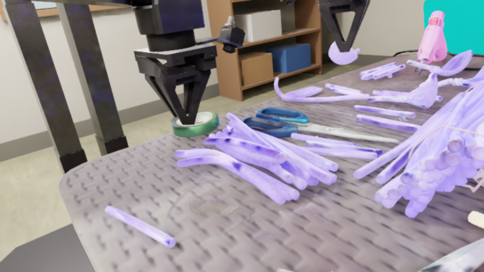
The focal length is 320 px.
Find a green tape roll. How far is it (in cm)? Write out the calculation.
Position in the image: (180, 130)
Edge pixels: (172, 129), (218, 119)
Apparent span = sqrt((218 - 172)^2 + (129 - 119)^2) = 47 px
Real span: about 5.8 cm
Depth = focal length * real span / apparent span = 320 * 5.8 / 47 = 39.5 cm
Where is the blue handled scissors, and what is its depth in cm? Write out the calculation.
Position in the image: (273, 122)
Edge pixels: (243, 118), (374, 134)
Apparent span = sqrt((374 - 243)^2 + (134 - 118)^2) = 132 px
Real span: about 15.6 cm
Depth = focal length * real span / apparent span = 320 * 15.6 / 132 = 37.8 cm
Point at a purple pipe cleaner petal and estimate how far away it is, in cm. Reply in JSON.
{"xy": [292, 97], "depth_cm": 49.1}
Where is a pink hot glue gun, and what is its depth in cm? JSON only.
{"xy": [433, 50], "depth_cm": 53.9}
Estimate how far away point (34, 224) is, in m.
1.539
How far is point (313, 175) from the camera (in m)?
0.256
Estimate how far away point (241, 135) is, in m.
0.351
